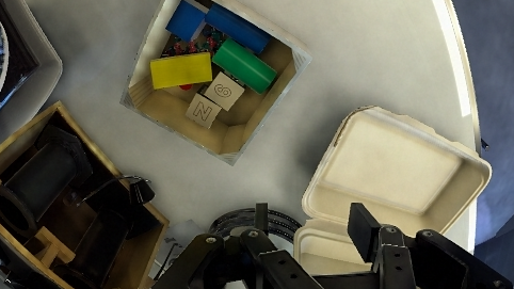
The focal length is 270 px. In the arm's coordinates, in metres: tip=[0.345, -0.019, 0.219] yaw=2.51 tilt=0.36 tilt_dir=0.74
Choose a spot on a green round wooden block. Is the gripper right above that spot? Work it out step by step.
Green round wooden block: at (260, 73)
Spot straight below the gripper: (298, 114)
Gap right in the picture ≈ -0.039 m
Gap up in the picture ≈ 0.057 m
Picture right, in the arm's axes = (cos(yaw), sin(yaw)) = (cos(2.51), sin(2.51)) = (-0.807, 0.590)
Picture up, in the arm's axes = (-sin(yaw), cos(yaw)) = (-0.590, -0.807)
Move = gap right × picture right + gap up × picture up = -0.039 × (-0.807, 0.590) + 0.057 × (-0.590, -0.807) = (-0.002, -0.069) m
Target = tip + move = (0.345, -0.019) + (-0.002, -0.069) = (0.343, -0.088) m
Distance to move = √((-0.002)² + (-0.069)²) = 0.069 m
Lined up (within 0.02 m)? 0.069 ≥ 0.02, so no
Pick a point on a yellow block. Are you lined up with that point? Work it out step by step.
Yellow block: at (193, 74)
Spot straight below the gripper: (298, 114)
Gap right in the picture ≈ -0.102 m
Gap up in the picture ≈ 0.055 m
Picture right, in the arm's axes = (cos(yaw), sin(yaw)) = (cos(2.51), sin(2.51)) = (-0.807, 0.590)
Picture up, in the arm's axes = (-sin(yaw), cos(yaw)) = (-0.590, -0.807)
Move = gap right × picture right + gap up × picture up = -0.102 × (-0.807, 0.590) + 0.055 × (-0.590, -0.807) = (0.050, -0.105) m
Target = tip + move = (0.345, -0.019) + (0.050, -0.105) = (0.395, -0.124) m
Distance to move = √(0.050² + (-0.105)²) = 0.116 m
Lined up (within 0.02 m)? 0.116 ≥ 0.02, so no
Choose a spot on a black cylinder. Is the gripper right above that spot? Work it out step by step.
Black cylinder: at (48, 180)
Spot straight below the gripper: (298, 114)
Gap right in the picture ≈ -0.296 m
Gap up in the picture ≈ -0.043 m
Picture right, in the arm's axes = (cos(yaw), sin(yaw)) = (cos(2.51), sin(2.51)) = (-0.807, 0.590)
Picture up, in the arm's axes = (-sin(yaw), cos(yaw)) = (-0.590, -0.807)
Move = gap right × picture right + gap up × picture up = -0.296 × (-0.807, 0.590) + (-0.043) × (-0.590, -0.807) = (0.264, -0.140) m
Target = tip + move = (0.345, -0.019) + (0.264, -0.140) = (0.609, -0.159) m
Distance to move = √(0.264² + (-0.140)²) = 0.299 m
Lined up (within 0.02 m)? 0.299 ≥ 0.02, so no
